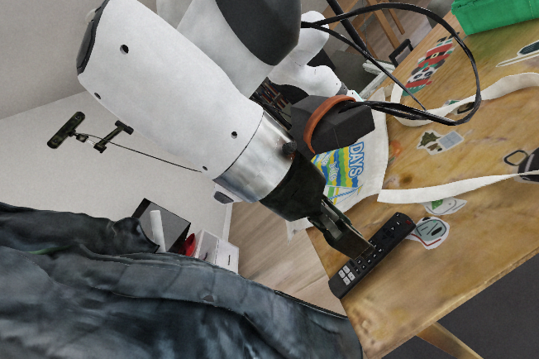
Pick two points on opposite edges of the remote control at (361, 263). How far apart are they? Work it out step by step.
Real span ≈ 16.0 cm
Edges: (332, 293), (409, 216)
Apparent span = √((409 − 332)² + (293 − 216)²) = 109 px
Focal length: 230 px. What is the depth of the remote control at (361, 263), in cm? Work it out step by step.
Depth = focal length × real span ÷ apparent span = 230 × 16.0 ÷ 109 = 33.8 cm
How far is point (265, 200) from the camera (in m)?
0.245
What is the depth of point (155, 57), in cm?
15.5
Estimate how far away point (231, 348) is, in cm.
35.3
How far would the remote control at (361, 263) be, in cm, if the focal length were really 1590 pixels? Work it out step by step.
Depth = focal length × real span ÷ apparent span = 1590 × 16.0 ÷ 109 = 233.4 cm
